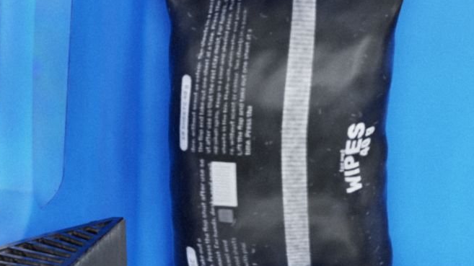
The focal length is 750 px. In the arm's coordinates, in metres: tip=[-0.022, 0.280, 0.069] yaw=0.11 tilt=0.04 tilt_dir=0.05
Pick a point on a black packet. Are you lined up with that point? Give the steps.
Black packet: at (294, 206)
Spot straight below the gripper: (318, 207)
Gap right in the picture ~ -0.008 m
Gap up in the picture ~ 0.001 m
Picture right, in the arm's axes = (cos(yaw), sin(yaw)) = (cos(0.11), sin(0.11)) = (0.994, 0.110)
Picture up, in the arm's axes = (-sin(yaw), cos(yaw)) = (-0.110, 0.994)
Move = gap right * picture right + gap up * picture up = -0.008 * (0.994, 0.110) + 0.001 * (-0.110, 0.994) = (-0.008, 0.000) m
Goal = tip + move = (-0.022, 0.280) + (-0.008, 0.000) = (-0.030, 0.280) m
Length of the move = sqrt((-0.008)**2 + 0.000**2) = 0.008 m
Lined up (within 0.02 m)? 0.008 < 0.02, so yes
